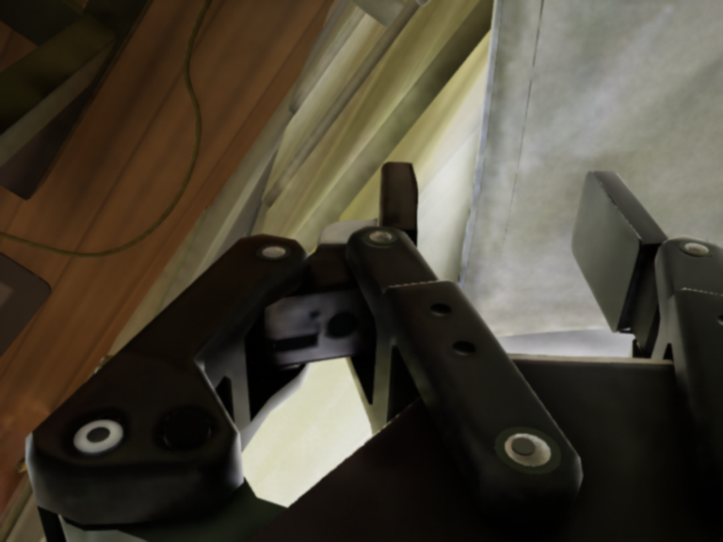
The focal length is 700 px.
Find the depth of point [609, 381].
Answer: 0.096 metres
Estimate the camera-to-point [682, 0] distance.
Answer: 0.174 metres
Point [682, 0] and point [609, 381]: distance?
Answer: 0.122 metres
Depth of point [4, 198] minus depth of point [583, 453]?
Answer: 1.188 metres
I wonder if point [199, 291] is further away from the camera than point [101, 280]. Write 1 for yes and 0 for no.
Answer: 0
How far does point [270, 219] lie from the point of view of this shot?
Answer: 0.426 metres
